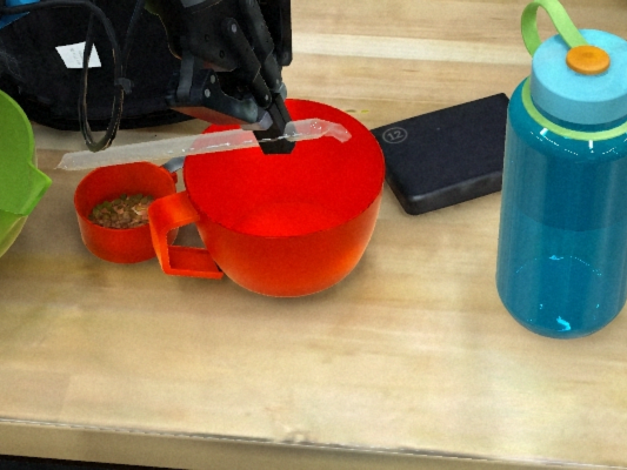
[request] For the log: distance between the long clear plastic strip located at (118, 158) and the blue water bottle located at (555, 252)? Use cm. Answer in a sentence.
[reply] Between the long clear plastic strip located at (118, 158) and the blue water bottle located at (555, 252), the distance is 29.8 centimeters.
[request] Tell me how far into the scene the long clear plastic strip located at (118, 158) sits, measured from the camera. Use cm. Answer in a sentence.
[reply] The distance between the camera and the long clear plastic strip located at (118, 158) comes out to 109.3 centimeters.
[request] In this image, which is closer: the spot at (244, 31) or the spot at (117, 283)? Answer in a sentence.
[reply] Of the spot at (244, 31) and the spot at (117, 283), the one in front from the camera's view is the spot at (244, 31).
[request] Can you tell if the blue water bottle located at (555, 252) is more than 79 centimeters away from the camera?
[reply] Yes.
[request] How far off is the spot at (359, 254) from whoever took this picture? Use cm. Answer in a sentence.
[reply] The depth at the spot at (359, 254) is 112.2 centimeters.
